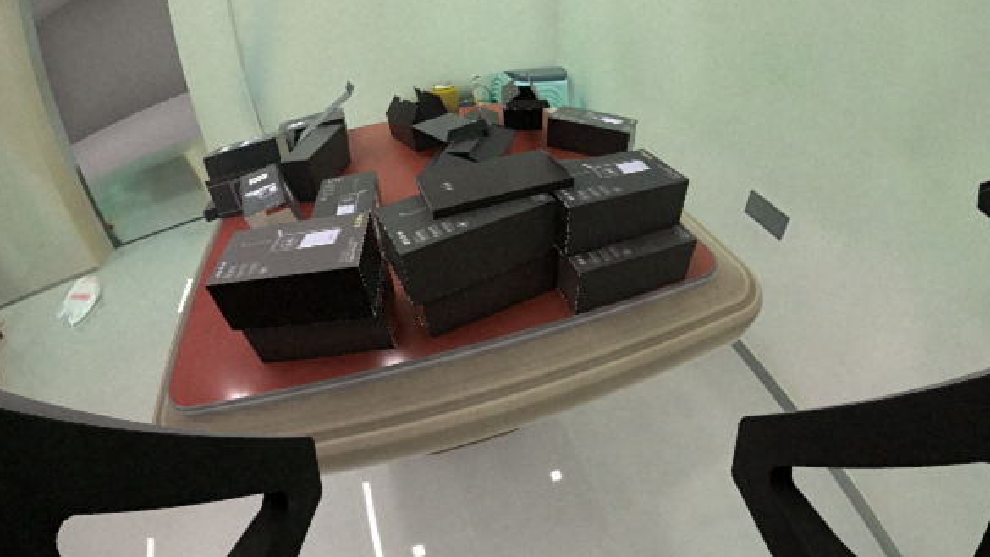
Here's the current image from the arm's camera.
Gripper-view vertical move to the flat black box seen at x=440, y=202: Up
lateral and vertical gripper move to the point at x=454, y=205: Left 6 centimetres, up 10 centimetres
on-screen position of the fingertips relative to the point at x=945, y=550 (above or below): Above
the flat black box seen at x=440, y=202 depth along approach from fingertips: 35 centimetres
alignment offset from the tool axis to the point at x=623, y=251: Right 14 centimetres, up 6 centimetres
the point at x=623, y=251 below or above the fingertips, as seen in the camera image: Above
